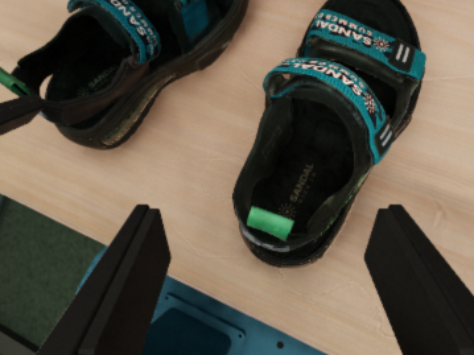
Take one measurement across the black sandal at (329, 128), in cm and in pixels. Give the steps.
Real size ≈ 6.7 cm
Endpoints: (262, 86), (380, 160)
Size in pixels = sqrt((380 - 262)^2 + (160 - 86)^2) = 139 px
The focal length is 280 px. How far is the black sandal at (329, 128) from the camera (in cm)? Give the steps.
Depth = focal length * real size / size in pixels = 280 * 6.7 / 139 = 13.5 cm
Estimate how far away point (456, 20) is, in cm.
19.8
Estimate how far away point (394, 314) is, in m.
0.074
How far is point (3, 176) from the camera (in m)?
0.261
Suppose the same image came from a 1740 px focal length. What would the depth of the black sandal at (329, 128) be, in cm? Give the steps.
Depth = focal length * real size / size in pixels = 1740 * 6.7 / 139 = 83.9 cm
